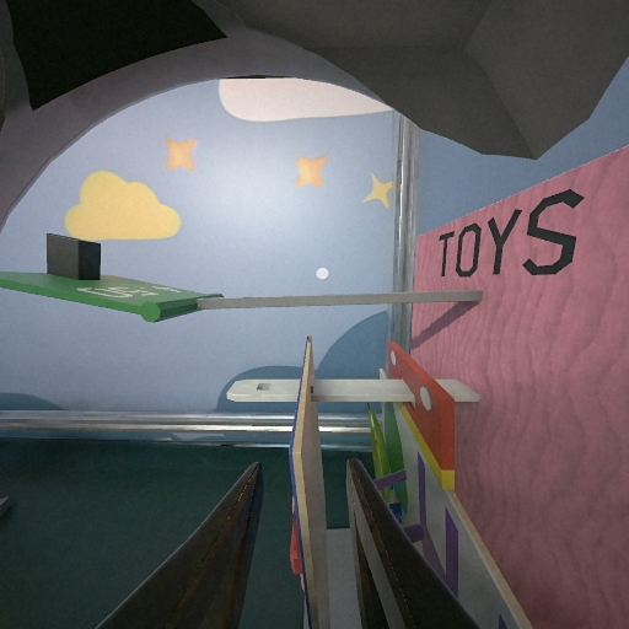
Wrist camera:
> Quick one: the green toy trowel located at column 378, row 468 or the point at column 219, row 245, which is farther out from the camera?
The more distant is the point at column 219, row 245.
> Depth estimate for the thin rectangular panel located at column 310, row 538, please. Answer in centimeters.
Approximately 6.5 centimeters.
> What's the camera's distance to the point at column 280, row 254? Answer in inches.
It's 16.5 inches away.
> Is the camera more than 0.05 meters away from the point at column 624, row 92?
Yes
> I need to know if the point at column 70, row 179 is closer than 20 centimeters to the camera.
No
